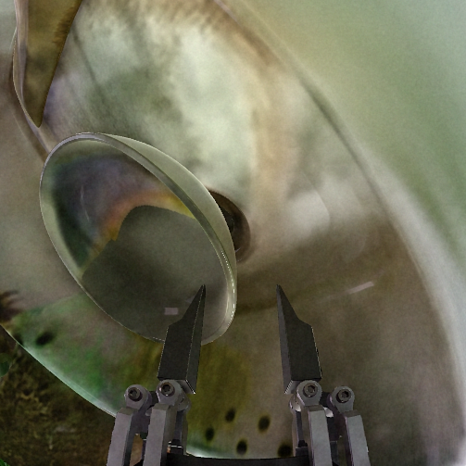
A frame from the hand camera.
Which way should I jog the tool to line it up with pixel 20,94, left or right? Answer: The answer is left.
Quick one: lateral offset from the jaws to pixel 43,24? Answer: Around 152 millimeters to the left.
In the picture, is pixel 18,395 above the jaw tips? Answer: No.
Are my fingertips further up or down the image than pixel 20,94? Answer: In the image, the fingertips appear further down.
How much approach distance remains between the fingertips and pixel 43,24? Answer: 71 millimeters or so.
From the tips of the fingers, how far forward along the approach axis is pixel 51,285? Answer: It's 26 millimeters.
